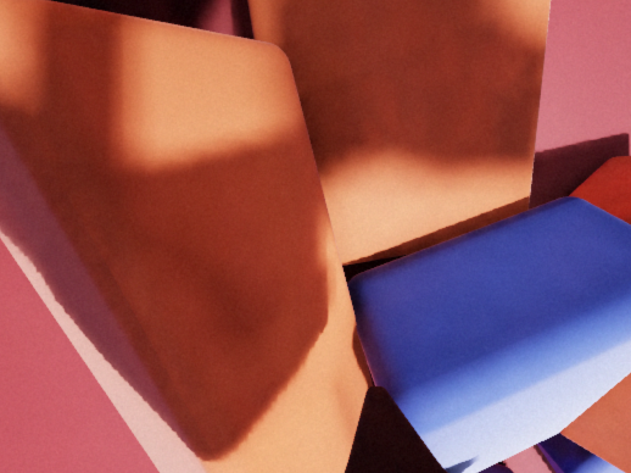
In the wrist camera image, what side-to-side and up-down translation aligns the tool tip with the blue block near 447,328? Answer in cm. It needs 3.2 cm right and 0.2 cm up.
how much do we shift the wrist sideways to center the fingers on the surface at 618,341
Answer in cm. Should be 9.4 cm right.
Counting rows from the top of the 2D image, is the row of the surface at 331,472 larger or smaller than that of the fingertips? The row number is larger for the surface at 331,472.
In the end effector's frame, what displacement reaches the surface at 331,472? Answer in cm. Go 1.5 cm left, 5.6 cm down and 2.5 cm forward.
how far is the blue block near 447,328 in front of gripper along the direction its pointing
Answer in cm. 3.6 cm from the fingertips.
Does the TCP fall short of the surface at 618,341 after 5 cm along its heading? no
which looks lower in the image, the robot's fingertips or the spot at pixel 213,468 The spot at pixel 213,468 is lower in the image.
